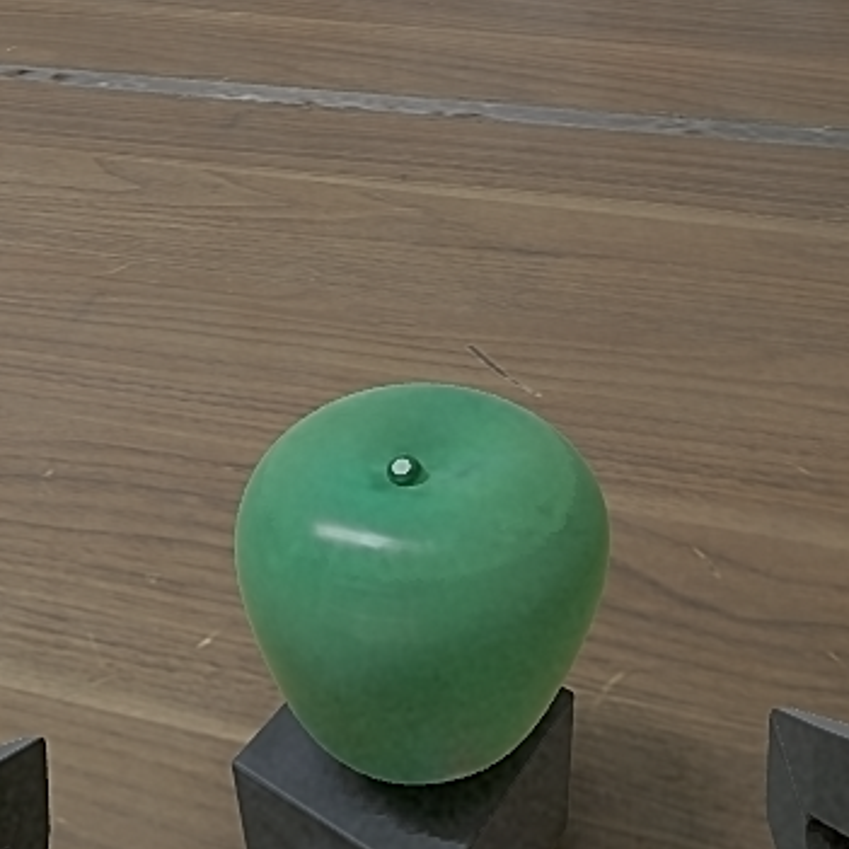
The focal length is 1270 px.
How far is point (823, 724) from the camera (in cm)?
14.1
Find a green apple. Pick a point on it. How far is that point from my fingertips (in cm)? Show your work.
Where the fingertips would meet: pixel (408, 773), depth: about 15.6 cm
Green apple: pixel (402, 581), depth: about 21.8 cm
Ahead = object depth - fingertip depth = 21.8 - 15.6 = 6.2 cm
Right of the fingertips: about 0.0 cm
Down from the fingertips: about -0.7 cm
Total distance = sqrt(ahead^2 + right^2 + down^2) = sqrt(6.2^2 + 0.0^2 + (-0.7)^2) = 6.2 cm
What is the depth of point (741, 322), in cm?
47.2
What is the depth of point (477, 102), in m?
0.634
